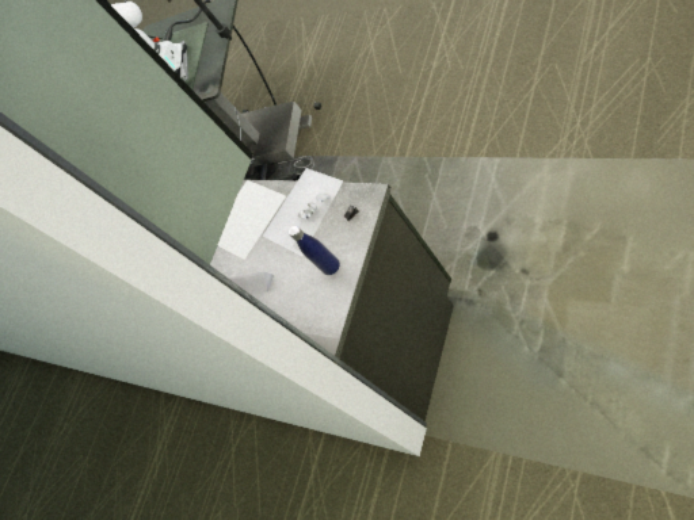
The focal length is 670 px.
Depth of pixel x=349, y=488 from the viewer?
Roughly 2.83 metres.
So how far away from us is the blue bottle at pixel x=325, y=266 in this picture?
Its depth is about 2.21 metres.
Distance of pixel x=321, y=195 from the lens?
It's roughly 2.40 metres from the lens.
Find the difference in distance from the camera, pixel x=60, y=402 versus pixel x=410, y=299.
1.19 metres farther.
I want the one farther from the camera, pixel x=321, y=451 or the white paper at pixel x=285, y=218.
That's pixel x=321, y=451.
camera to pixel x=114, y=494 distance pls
Roughly 3.34 metres from the viewpoint.
